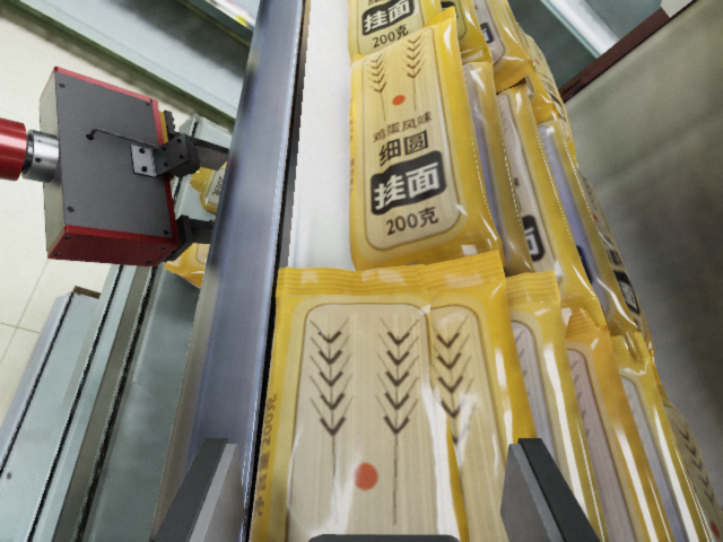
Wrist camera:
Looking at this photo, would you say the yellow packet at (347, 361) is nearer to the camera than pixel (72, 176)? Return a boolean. true
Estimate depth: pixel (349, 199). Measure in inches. 11.9
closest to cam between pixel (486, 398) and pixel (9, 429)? pixel (486, 398)
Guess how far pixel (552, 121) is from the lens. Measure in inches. 15.9
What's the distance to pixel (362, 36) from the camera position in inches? 15.6
